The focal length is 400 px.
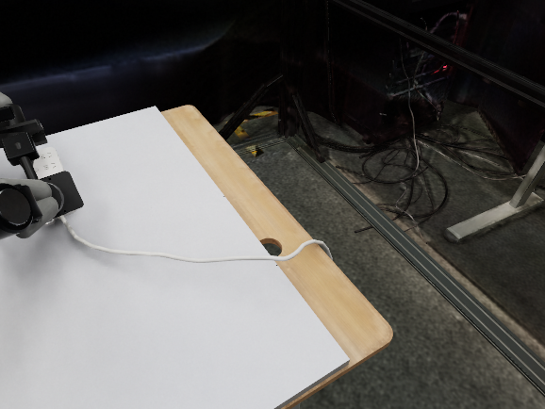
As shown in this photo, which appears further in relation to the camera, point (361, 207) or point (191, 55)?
point (191, 55)

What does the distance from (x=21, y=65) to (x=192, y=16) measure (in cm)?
78.3

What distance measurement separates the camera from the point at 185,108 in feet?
3.523

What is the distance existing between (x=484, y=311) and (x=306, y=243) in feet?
3.129

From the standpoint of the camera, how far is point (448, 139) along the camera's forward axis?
2073 mm

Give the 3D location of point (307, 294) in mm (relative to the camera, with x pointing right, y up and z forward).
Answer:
(58, -148, 654)

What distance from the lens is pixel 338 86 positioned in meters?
2.048

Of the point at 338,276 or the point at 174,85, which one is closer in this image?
the point at 338,276

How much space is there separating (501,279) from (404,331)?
1.464 ft

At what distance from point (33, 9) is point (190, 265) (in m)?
1.571

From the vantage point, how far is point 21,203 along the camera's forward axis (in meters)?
0.488

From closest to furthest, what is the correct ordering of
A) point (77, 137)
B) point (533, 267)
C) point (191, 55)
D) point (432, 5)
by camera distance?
1. point (77, 137)
2. point (533, 267)
3. point (432, 5)
4. point (191, 55)

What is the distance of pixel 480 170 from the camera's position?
74.07 inches

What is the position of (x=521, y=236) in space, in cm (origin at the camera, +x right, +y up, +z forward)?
(99.3, -12.6, 159.5)

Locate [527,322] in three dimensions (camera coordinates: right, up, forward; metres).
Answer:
(0.840, -0.390, 1.317)

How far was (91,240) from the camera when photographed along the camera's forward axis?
0.709m

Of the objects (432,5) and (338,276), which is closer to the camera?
(338,276)

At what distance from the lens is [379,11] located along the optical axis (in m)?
1.371

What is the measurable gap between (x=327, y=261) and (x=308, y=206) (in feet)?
3.295

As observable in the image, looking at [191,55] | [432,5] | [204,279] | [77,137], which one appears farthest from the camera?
[191,55]

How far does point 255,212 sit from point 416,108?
4.866 ft

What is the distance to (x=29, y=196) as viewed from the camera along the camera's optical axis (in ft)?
1.769

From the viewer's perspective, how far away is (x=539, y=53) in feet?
5.646
